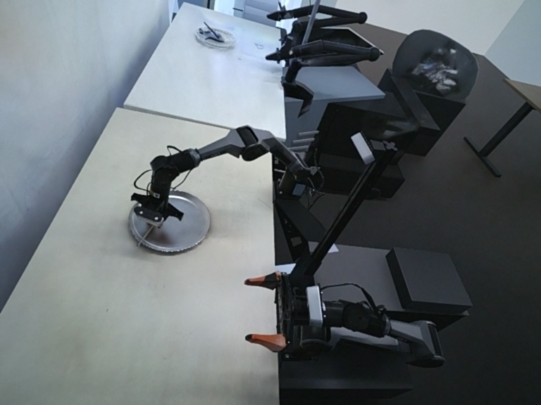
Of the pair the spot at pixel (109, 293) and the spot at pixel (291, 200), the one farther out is the spot at pixel (291, 200).
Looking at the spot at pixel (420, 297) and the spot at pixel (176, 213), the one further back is the spot at pixel (420, 297).
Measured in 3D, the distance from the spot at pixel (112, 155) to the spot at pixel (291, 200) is 703 millimetres.
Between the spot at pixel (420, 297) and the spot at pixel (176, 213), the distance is 900 millimetres.
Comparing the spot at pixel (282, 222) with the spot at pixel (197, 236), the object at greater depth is the spot at pixel (282, 222).
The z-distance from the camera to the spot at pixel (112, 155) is 1201 millimetres.
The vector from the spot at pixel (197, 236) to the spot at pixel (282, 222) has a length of 373 millimetres.
